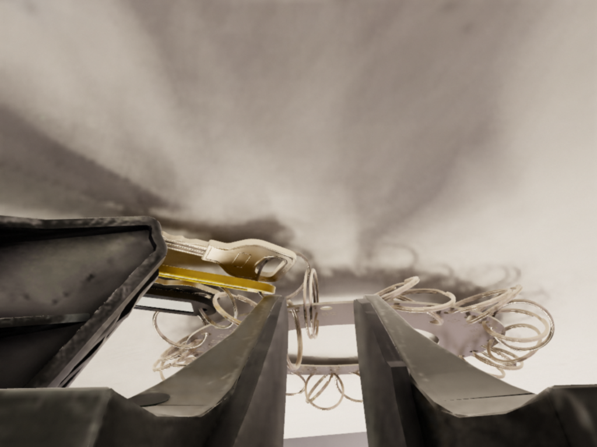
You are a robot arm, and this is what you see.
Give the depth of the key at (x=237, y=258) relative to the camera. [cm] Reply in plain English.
From where the picture was taken, the key at (x=237, y=258) is about 14.0 centimeters away.
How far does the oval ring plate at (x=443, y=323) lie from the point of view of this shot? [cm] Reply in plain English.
In camera coordinates, the oval ring plate at (x=443, y=323) has a depth of 18.3 centimeters.
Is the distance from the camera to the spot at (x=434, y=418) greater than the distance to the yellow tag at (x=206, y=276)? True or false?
false
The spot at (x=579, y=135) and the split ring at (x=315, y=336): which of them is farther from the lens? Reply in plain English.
Of the pair the spot at (x=579, y=135) and the split ring at (x=315, y=336), the one farther out is the split ring at (x=315, y=336).
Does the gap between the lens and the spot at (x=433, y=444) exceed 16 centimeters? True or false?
false
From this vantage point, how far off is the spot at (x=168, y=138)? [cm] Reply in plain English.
Along the camera's viewing axis, the spot at (x=168, y=138) is 10.6 centimeters out.
